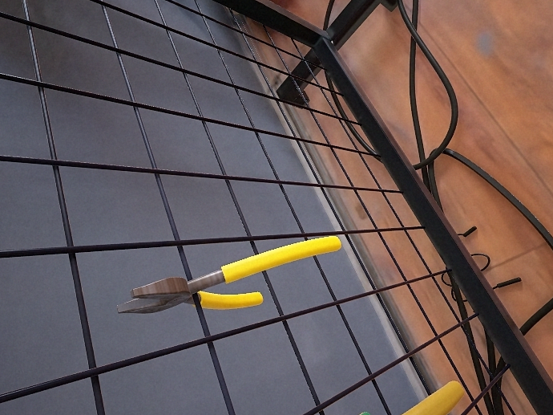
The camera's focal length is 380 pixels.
direct distance the black wire grid rack at [374, 128]–the yellow handled cutters at [147, 295]: 50 centimeters
the black wire grid rack at [374, 128] z distance from camera: 63 centimeters
the yellow handled cutters at [147, 295]-the surface at [336, 238] closer to camera: the yellow handled cutters at [147, 295]
